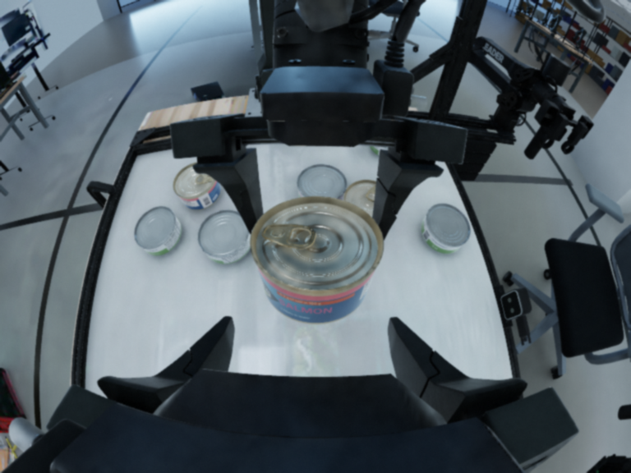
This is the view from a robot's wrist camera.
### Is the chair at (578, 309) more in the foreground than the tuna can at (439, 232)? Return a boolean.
false

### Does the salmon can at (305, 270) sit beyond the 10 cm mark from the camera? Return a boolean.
true

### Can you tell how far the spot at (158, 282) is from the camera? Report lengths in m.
The z-distance from the camera to the spot at (158, 282) is 0.402 m.

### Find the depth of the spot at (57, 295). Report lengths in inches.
Looking through the camera, the spot at (57, 295) is about 44.9 in away.

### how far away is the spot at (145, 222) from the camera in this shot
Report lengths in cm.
Along the camera's viewing axis, the spot at (145, 222) is 42.2 cm out.

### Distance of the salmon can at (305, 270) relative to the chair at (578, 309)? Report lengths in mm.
The real-world distance between the chair at (578, 309) and the salmon can at (305, 270) is approximately 1157 mm.

